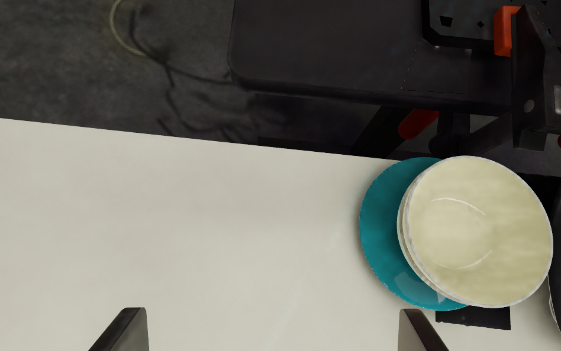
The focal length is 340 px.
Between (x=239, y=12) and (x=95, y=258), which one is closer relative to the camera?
(x=95, y=258)

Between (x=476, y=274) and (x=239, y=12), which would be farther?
(x=239, y=12)

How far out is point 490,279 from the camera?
0.649ft

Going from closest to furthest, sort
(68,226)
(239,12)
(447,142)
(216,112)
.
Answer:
(68,226)
(239,12)
(447,142)
(216,112)

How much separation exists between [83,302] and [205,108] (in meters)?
0.939

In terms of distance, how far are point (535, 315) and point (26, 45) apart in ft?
4.727

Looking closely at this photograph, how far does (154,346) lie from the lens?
0.205m

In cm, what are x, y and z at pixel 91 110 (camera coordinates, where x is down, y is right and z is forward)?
(-20.4, -59.3, 107.3)

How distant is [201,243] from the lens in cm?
22.2

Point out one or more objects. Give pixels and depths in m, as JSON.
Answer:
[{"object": "cream bowl", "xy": [470, 232], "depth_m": 0.216}]

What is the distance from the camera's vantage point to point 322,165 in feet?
0.787

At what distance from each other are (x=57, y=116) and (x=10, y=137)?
98.3cm

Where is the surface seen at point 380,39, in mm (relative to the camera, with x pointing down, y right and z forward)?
(-100, 74, 247)

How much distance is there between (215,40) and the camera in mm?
1162

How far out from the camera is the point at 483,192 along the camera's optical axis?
0.212 meters

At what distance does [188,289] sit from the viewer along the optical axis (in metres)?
0.214

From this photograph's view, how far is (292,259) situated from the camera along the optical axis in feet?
0.728

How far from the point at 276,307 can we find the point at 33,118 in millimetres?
1164
